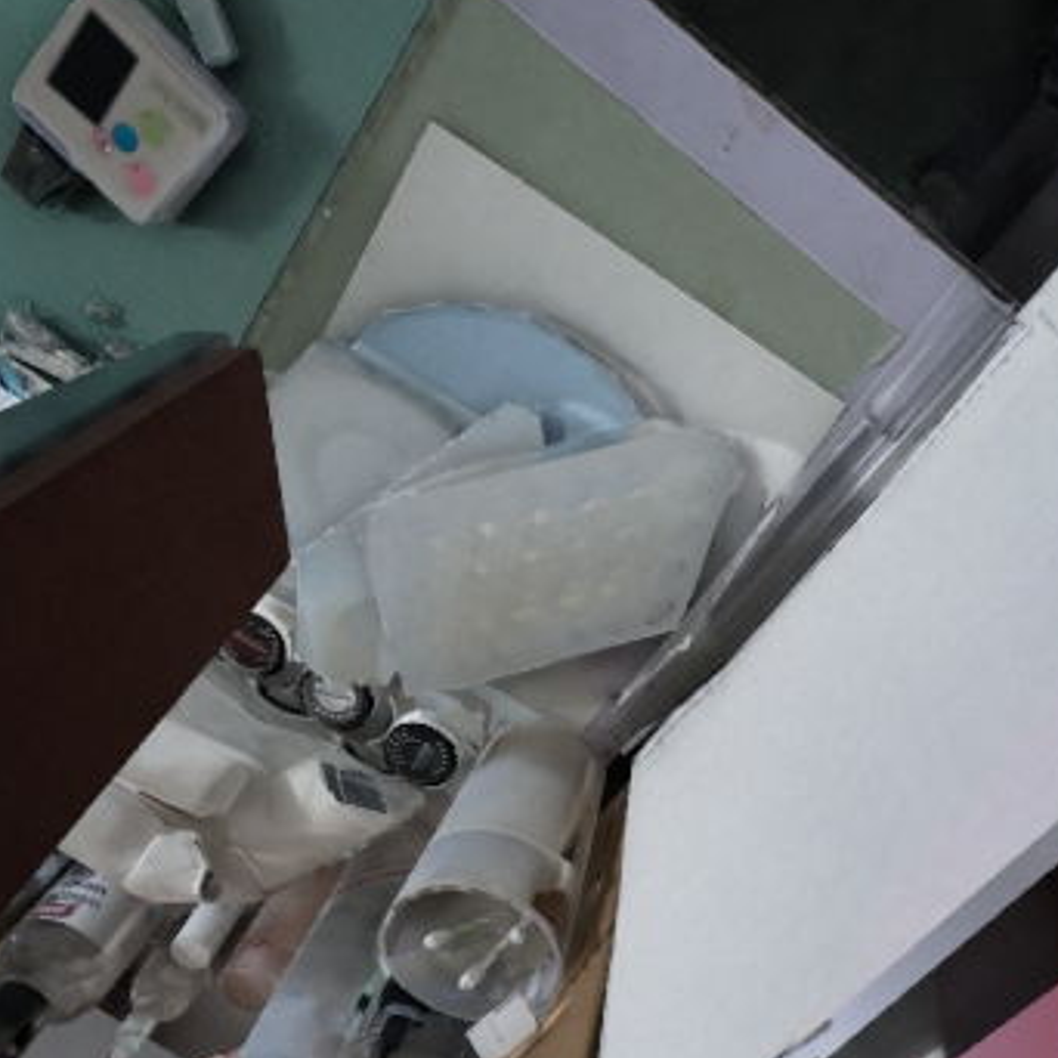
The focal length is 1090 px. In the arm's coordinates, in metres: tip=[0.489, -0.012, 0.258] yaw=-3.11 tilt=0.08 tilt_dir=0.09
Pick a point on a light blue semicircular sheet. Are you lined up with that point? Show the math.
Light blue semicircular sheet: at (558, 372)
Where the gripper would land: (772, 174)
Error right in the image ≈ -0.061 m
Error up in the image ≈ -0.057 m
Image right, in the arm's axes = (cos(yaw), sin(yaw)) = (cos(-3.11), sin(-3.11)) = (-1.000, -0.032)
Image up, in the arm's axes = (-sin(yaw), cos(yaw)) = (0.032, -1.000)
Move = error right * image right + error up * image up = -0.061 * (-1.000, -0.032) + (-0.057) * (0.032, -1.000) = (0.059, 0.059) m
Target = tip + move = (0.489, -0.012) + (0.059, 0.059) = (0.548, 0.047) m
Length of the move = sqrt(0.059^2 + 0.059^2) = 0.083 m
Lined up (within 0.02 m)? 0.083 >= 0.02, so no
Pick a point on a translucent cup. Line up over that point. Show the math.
Translucent cup: at (493, 842)
Where the gripper would land: (772, 174)
Error right in the image ≈ -0.072 m
Error up in the image ≈ -0.189 m
Image right, in the arm's axes = (cos(yaw), sin(yaw)) = (cos(-3.11), sin(-3.11)) = (-1.000, -0.032)
Image up, in the arm's axes = (-sin(yaw), cos(yaw)) = (0.032, -1.000)
Move = error right * image right + error up * image up = -0.072 * (-1.000, -0.032) + (-0.189) * (0.032, -1.000) = (0.066, 0.191) m
Target = tip + move = (0.489, -0.012) + (0.066, 0.191) = (0.555, 0.179) m
Length of the move = sqrt(0.066^2 + 0.191^2) = 0.202 m
Lined up already (within 0.02 m)? 0.202 >= 0.02, so no
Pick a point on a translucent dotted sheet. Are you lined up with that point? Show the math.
Translucent dotted sheet: at (558, 564)
Where the gripper would land: (772, 174)
Error right in the image ≈ -0.060 m
Error up in the image ≈ -0.115 m
Image right, in the arm's axes = (cos(yaw), sin(yaw)) = (cos(-3.11), sin(-3.11)) = (-1.000, -0.032)
Image up, in the arm's axes = (-sin(yaw), cos(yaw)) = (0.032, -1.000)
Move = error right * image right + error up * image up = -0.060 * (-1.000, -0.032) + (-0.115) * (0.032, -1.000) = (0.056, 0.117) m
Target = tip + move = (0.489, -0.012) + (0.056, 0.117) = (0.545, 0.105) m
Length of the move = sqrt(0.056^2 + 0.117^2) = 0.130 m
Lined up (within 0.02 m)? 0.130 >= 0.02, so no
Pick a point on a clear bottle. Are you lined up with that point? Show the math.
Clear bottle: at (38, 988)
Where the gripper would land: (772, 174)
Error right in the image ≈ -0.225 m
Error up in the image ≈ -0.248 m
Image right, in the arm's axes = (cos(yaw), sin(yaw)) = (cos(-3.11), sin(-3.11)) = (-1.000, -0.032)
Image up, in the arm's axes = (-sin(yaw), cos(yaw)) = (0.032, -1.000)
Move = error right * image right + error up * image up = -0.225 * (-1.000, -0.032) + (-0.248) * (0.032, -1.000) = (0.217, 0.255) m
Target = tip + move = (0.489, -0.012) + (0.217, 0.255) = (0.706, 0.243) m
Length of the move = sqrt(0.217^2 + 0.255^2) = 0.335 m
Lined up (within 0.02 m)? 0.335 >= 0.02, so no
